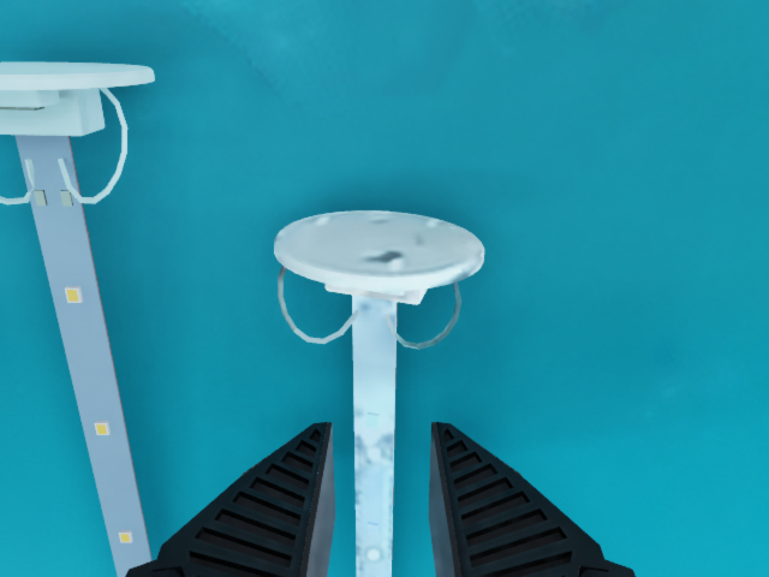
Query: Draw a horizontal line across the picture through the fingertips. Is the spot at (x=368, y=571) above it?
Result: no
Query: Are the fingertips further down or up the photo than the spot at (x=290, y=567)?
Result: up
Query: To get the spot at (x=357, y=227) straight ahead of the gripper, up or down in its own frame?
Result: up
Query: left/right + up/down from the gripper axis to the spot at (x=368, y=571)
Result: left 0.4 cm / down 3.6 cm
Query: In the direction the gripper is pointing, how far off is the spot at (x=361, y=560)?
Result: 0.6 cm
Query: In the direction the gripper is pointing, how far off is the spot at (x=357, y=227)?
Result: 0.6 cm
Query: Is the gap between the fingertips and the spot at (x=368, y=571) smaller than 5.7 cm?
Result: yes
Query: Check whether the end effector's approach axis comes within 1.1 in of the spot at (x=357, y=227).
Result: no
